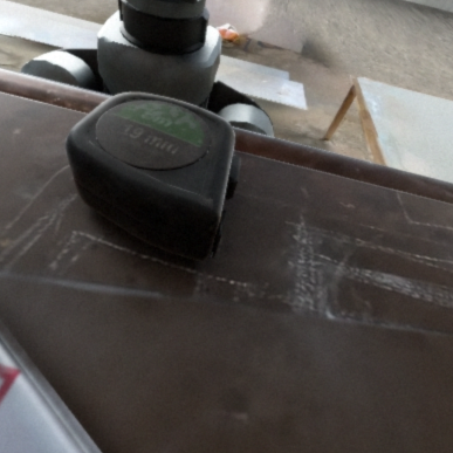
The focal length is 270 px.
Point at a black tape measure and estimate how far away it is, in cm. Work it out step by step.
Position in the image: (165, 164)
Edges: (65, 139), (232, 195)
Size in pixels = √((232 − 65)² + (195 − 139)²) = 176 px
True size ≈ 7.9 cm
Depth = focal length × true size ÷ size in pixels = 270 × 7.9 ÷ 176 = 12.1 cm
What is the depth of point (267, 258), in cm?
14.1
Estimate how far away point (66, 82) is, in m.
0.32
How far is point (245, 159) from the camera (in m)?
0.19
